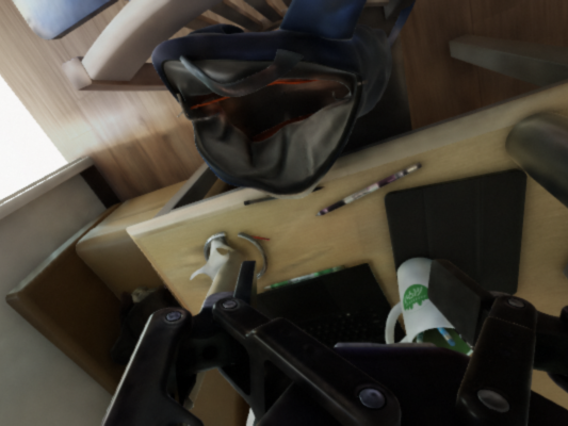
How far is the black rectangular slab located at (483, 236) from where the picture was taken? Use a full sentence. Relative to the camera, the black rectangular slab located at (483, 236) sits at a depth of 51.6 cm.
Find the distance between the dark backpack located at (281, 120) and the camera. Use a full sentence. From the viewpoint of this photo, the dark backpack located at (281, 120) is 57.2 cm away.
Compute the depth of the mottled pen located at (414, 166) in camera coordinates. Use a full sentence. Along the camera's viewing axis, the mottled pen located at (414, 166) is 47.5 cm out.
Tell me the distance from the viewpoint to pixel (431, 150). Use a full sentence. In camera coordinates, pixel (431, 150) has a depth of 46.8 cm.
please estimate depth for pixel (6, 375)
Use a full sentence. Along the camera's viewing axis, pixel (6, 375) is 95.9 cm out.
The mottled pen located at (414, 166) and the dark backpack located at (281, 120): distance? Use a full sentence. The 3D distance between the mottled pen located at (414, 166) and the dark backpack located at (281, 120) comes to 24.5 cm.
